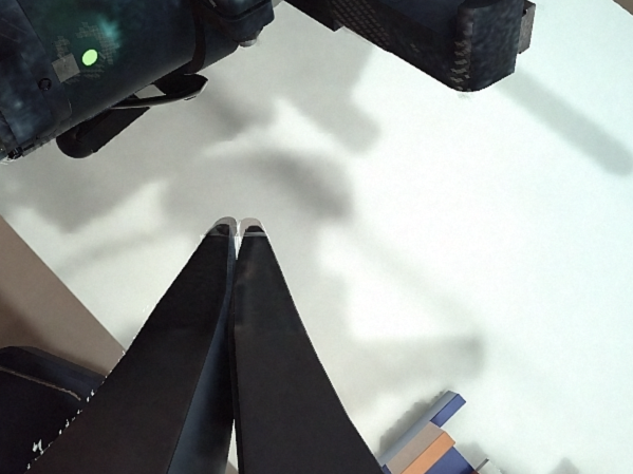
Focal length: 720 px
Length of the straight line joining the surface at <122, 178> and the surface at <610, 413>? 25.2 cm
From where this photo was taken, how far away is the surface at <349, 37>? 35.8 cm
Check whether the distance from the camera to the surface at <581, 127> is below 17 cm. (yes/no) No
Which is closest to the camera between the surface at <206, 286> and the surface at <617, 216>? The surface at <206, 286>
The surface at <349, 37> from the surface at <581, 127>, distance? 12.2 cm
Give me the depth of the surface at <402, 361>. 33.6 cm
